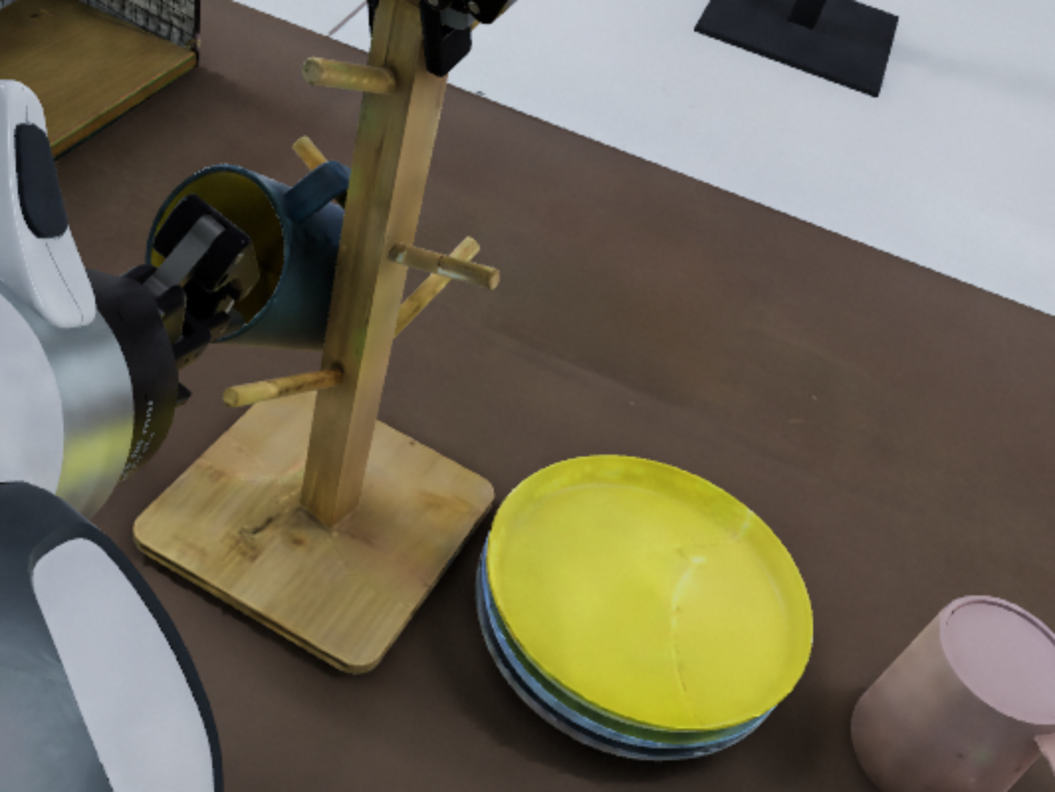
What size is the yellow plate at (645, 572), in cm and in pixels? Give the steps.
Physical size ≈ 18.7 cm
Edge pixels: (494, 517), (802, 671)
Size in pixels = √((802 - 494)² + (671 - 517)²) = 344 px
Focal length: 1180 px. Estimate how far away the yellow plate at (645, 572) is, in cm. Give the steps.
Depth = focal length × physical size / size in pixels = 1180 × 18.7 / 344 = 64.1 cm
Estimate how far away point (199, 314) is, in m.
0.46
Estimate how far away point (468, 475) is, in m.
0.73
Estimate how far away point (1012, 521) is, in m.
0.81
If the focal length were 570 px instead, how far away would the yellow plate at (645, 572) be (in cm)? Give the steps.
Depth = focal length × physical size / size in pixels = 570 × 18.7 / 344 = 31.0 cm
